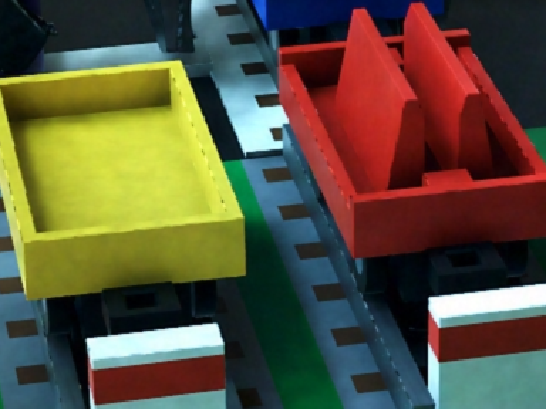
Say whether the point at (19, 398) is located less than 40 in from the camera that shot this.
Yes
From where this photo was taken, how far away is the point at (472, 365)? I need it in inches. Round it.
Approx. 25 in
What depth does the camera see the yellow wagon @ (131, 161) at? I need it in inches. Round it.
Approx. 28 in
How far do you reckon the point at (472, 365) is from the point at (526, 17)? I need it in inches. Round it.
Approx. 10 in
Quick one: depth of the red wagon @ (424, 192)? I need it in inches. Round it.
Approx. 26 in
Distance, the yellow wagon @ (131, 161) to the point at (484, 350)? I need it in inches. Round it.
Approx. 5 in
The point at (526, 17) vs the point at (484, 350): is the first one farther from the camera?
Yes
How much distance lies between the red wagon @ (424, 192) and the point at (320, 183), point to point? I need it in inches. Round it.
Approx. 2 in
